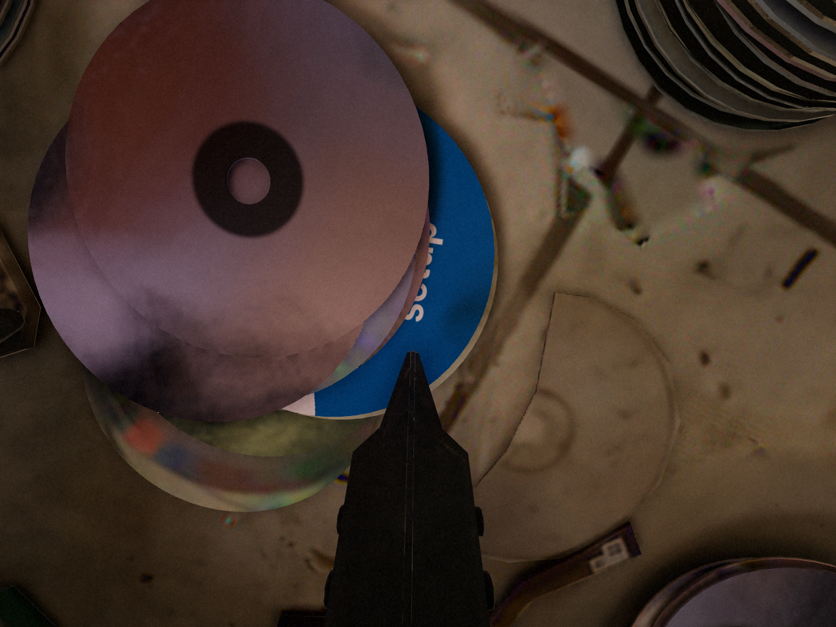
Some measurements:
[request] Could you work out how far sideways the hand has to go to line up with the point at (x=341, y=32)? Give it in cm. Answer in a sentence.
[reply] Compared with the fingertips, the point at (x=341, y=32) sits off to the side by 2.3 centimetres left.
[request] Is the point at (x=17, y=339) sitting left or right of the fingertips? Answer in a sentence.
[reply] The point at (x=17, y=339) is positioned to the gripper's left.
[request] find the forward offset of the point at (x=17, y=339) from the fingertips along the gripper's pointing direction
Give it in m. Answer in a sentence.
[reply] Along the gripper's pointing direction, the point at (x=17, y=339) lies ahead of the fingertips by 0.013 metres.
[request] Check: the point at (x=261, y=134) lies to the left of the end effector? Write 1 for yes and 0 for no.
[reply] 1
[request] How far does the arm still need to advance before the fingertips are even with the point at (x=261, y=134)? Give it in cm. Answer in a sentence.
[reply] The fingertips would draw even with the point at (x=261, y=134) after a forward move of 4.7 centimetres.
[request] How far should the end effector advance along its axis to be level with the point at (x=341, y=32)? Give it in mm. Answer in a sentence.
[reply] Counting only the direction the gripper points, the point at (x=341, y=32) is ahead of the jaw tips by 64 millimetres.
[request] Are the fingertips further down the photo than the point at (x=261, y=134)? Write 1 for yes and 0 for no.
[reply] 1.
